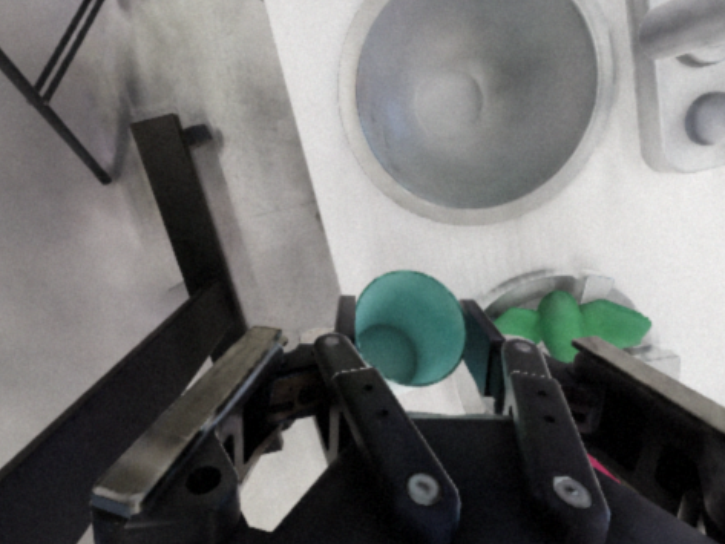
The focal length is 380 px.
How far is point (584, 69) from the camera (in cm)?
23.1
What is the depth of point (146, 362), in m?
0.387
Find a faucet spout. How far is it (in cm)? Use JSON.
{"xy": [693, 16], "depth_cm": 11.6}
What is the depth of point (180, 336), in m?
0.457
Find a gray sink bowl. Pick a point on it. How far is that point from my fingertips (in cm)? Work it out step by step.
Where the fingertips would meet: pixel (405, 317), depth ≈ 16.7 cm
Gray sink bowl: pixel (491, 126), depth ≈ 28.5 cm
Forward = object depth - fingertip depth = 28.5 - 16.7 = 11.8 cm
Right of the fingertips ≈ 8.0 cm
Down from the fingertips ≈ -11.3 cm
Total distance = √(forward² + right² + down²) = √(11.8² + 8.0² + (-11.3)²) = 18.2 cm
